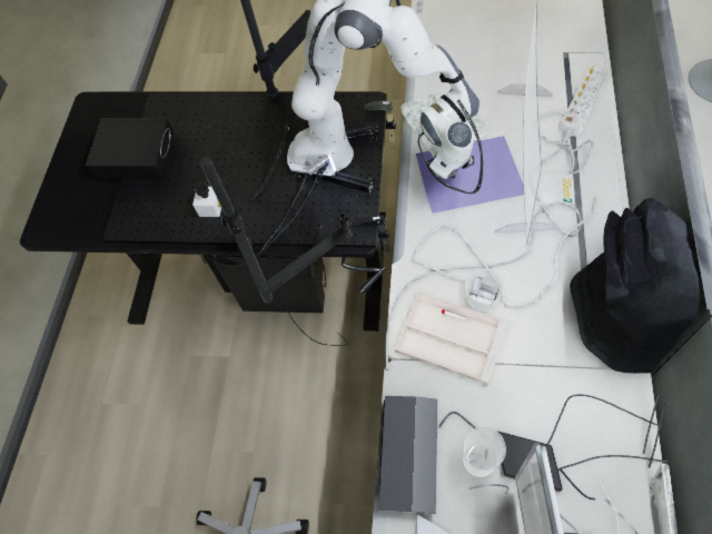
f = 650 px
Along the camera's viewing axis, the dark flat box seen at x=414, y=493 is one hundred sixty-nine centimetres out.
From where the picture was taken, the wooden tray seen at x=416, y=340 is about one hundred ninety-five centimetres away.
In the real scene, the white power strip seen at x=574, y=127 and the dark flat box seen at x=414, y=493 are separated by one hundred thirty-four centimetres, point to point.
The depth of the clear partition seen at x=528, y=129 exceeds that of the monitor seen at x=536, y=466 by seventy-two centimetres.
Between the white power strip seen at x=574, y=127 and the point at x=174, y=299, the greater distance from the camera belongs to the point at x=174, y=299.
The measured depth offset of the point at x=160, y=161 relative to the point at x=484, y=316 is thirty-two centimetres.
